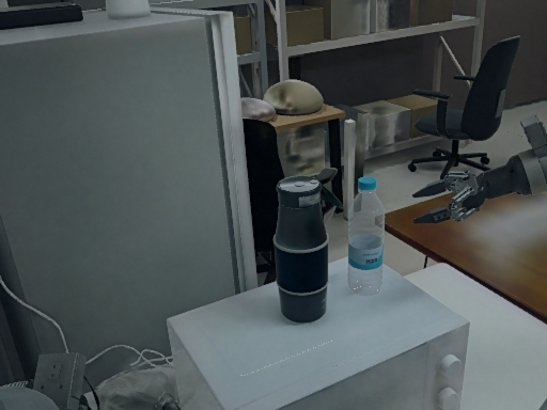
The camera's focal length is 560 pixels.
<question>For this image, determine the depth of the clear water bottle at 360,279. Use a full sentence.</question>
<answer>The camera's distance to the clear water bottle at 360,279 comes out to 103.9 centimetres.</answer>
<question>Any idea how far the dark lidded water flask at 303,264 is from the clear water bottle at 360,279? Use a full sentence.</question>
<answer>As the crow flies, the dark lidded water flask at 303,264 to the clear water bottle at 360,279 is 15.7 centimetres.</answer>
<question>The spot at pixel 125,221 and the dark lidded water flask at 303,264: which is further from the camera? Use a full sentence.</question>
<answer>Checking the spot at pixel 125,221 against the dark lidded water flask at 303,264, the farther from the camera turns out to be the spot at pixel 125,221.</answer>
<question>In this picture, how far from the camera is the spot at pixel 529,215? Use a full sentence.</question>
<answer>The spot at pixel 529,215 lies at roughly 194.6 centimetres from the camera.</answer>
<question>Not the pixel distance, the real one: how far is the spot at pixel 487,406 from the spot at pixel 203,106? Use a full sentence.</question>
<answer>The straight-line distance between the spot at pixel 487,406 and the spot at pixel 203,106 is 87.2 centimetres.</answer>
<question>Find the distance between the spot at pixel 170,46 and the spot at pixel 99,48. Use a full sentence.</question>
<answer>The real-world distance between the spot at pixel 170,46 and the spot at pixel 99,48 is approximately 14.9 centimetres.</answer>
